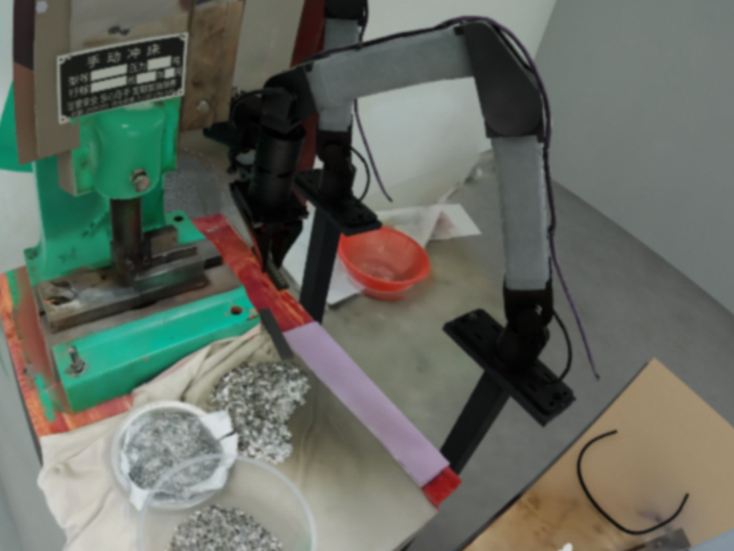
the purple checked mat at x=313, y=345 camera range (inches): 25.7
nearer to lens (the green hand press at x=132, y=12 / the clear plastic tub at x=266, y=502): green hand press
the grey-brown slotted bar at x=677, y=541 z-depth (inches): 18.6
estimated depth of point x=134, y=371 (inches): 20.5
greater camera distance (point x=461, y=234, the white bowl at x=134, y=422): point x=461, y=234
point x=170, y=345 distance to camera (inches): 21.4
